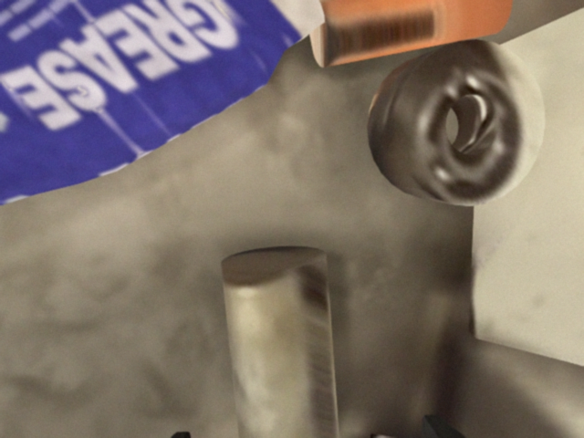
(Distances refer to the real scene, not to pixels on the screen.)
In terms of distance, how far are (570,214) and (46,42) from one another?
0.151m

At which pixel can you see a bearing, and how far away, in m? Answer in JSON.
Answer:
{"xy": [419, 115], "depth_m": 0.149}

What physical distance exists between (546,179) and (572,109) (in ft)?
0.072

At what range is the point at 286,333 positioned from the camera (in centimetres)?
14.2

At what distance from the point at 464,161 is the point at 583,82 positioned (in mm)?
42

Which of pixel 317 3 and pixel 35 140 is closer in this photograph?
pixel 35 140

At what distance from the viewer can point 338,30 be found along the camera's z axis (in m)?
0.146

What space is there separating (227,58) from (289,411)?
99mm

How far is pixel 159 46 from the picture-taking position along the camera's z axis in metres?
0.133

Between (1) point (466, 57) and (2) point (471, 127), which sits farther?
(2) point (471, 127)

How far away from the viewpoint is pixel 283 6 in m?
0.143

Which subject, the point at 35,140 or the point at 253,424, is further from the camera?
the point at 253,424

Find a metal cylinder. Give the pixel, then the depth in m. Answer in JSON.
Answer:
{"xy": [292, 403], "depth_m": 0.145}

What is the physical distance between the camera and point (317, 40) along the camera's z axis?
0.158 meters

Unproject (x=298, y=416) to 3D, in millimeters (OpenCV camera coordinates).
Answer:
(2, 56, 146)

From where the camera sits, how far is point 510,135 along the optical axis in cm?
15.7

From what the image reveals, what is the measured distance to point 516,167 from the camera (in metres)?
0.159

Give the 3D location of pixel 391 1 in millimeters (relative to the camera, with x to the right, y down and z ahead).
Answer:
(29, -63, 148)

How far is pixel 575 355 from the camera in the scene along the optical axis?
13.7 cm
